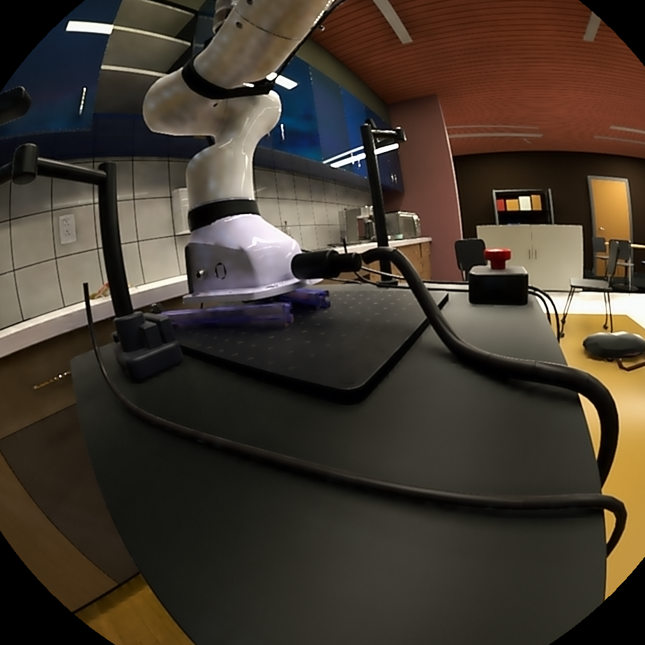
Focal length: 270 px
Judging from the image, how far is the cupboard door at <337, 125> from the spot at <429, 342>?
Answer: It's about 79.2 in.
Judging from the image, how far is the spot at <307, 116> from the spot at <65, 177>?
Answer: It's about 65.1 in.
Judging from the image, how far is the spot at <257, 509> from the spot at <273, 238>?
Answer: It's about 12.5 in.
Judging from the image, how far is the spot at <206, 29> from the spot at <393, 530>?
Answer: It's about 58.8 in.
Is the camera more than 2 in away from the spot at <257, 509>? (yes/no)
Answer: Yes
How much distance separates the camera from the cupboard door at <337, 125>?
Answer: Roughly 64.5 in.
What depth would a depth sensor at the camera report for the spot at <65, 177>?
Answer: I'd say 6.3 in.
Which is closer to where the photo was taken from, the spot at <206, 29> or the spot at <429, 342>?
Answer: I'd say the spot at <429, 342>.
